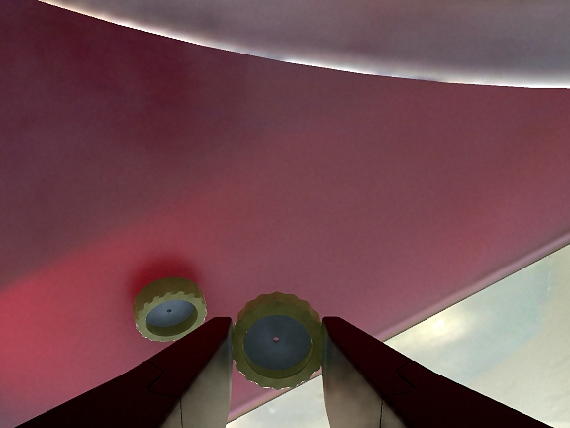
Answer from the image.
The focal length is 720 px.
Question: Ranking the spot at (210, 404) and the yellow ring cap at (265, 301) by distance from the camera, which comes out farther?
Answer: The yellow ring cap at (265, 301) is deeper.

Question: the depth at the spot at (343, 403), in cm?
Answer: 13.0 cm, roughly.

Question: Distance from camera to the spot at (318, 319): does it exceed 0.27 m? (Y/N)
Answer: N

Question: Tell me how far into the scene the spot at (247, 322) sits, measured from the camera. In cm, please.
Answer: I'd estimate 15.3 cm.

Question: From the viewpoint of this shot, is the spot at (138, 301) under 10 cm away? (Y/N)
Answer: N

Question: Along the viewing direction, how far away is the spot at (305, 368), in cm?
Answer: The camera is 15.5 cm from the spot at (305, 368).

